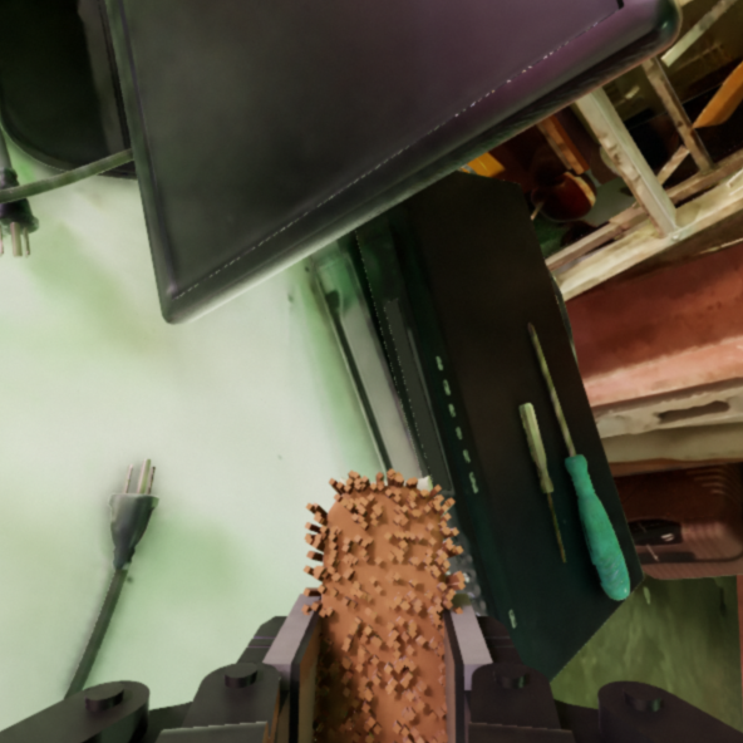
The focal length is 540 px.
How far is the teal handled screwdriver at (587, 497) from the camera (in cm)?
47.0
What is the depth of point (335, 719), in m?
0.105
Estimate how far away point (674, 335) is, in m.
1.169
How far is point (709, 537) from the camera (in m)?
1.670
